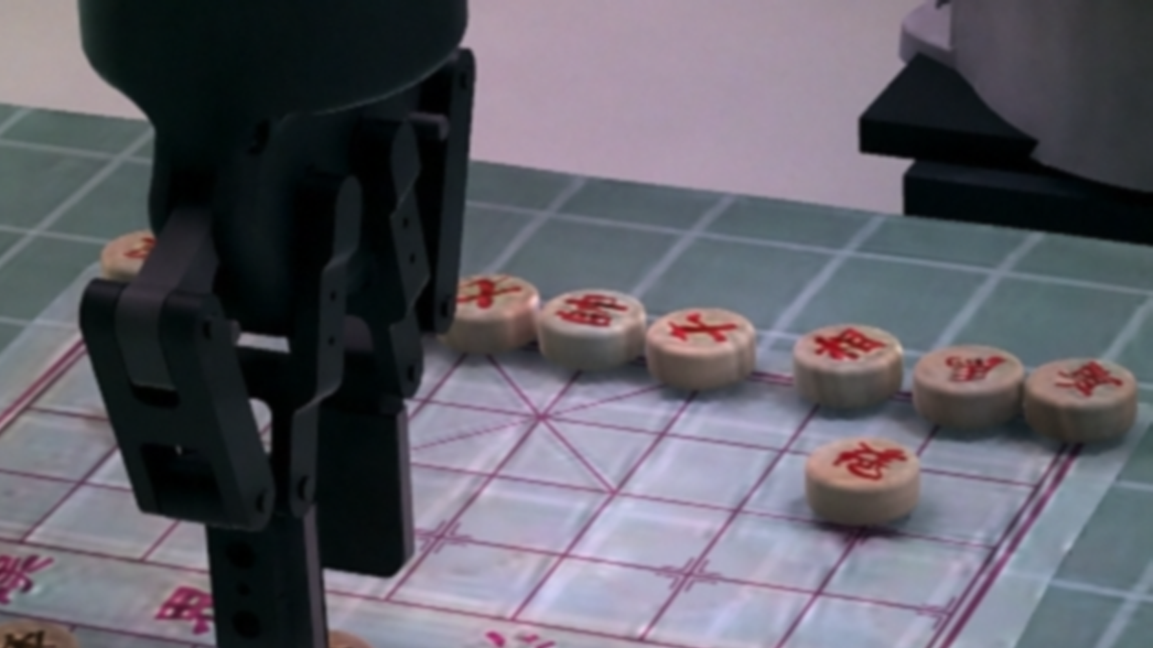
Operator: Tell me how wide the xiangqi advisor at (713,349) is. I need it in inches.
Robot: 1.0
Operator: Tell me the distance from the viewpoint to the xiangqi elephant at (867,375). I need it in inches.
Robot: 45.8
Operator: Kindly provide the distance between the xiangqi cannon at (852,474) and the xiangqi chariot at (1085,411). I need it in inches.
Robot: 2.4
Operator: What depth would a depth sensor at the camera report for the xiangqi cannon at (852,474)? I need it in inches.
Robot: 43.9
